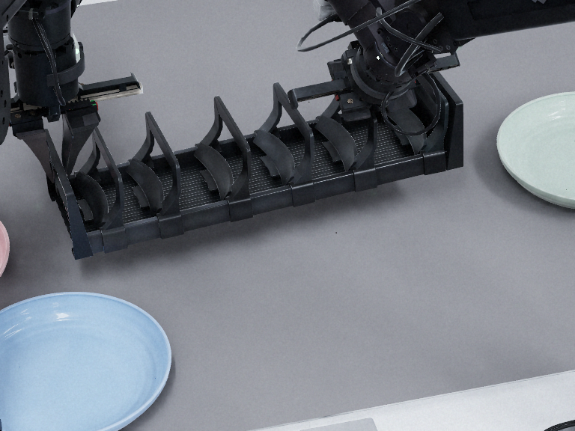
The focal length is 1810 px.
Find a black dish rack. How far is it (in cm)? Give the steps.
Position in the image: (272, 161)
Endpoints: (50, 196), (463, 112)
Apparent span = √((463 - 50)² + (196 - 112)²) = 421 px
True span ≈ 41.1 cm
Distance = focal length × true span / apparent span = 1810 × 41.1 / 421 = 176.7 cm
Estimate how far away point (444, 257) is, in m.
1.795
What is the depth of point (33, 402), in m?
1.636
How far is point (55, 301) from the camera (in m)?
1.721
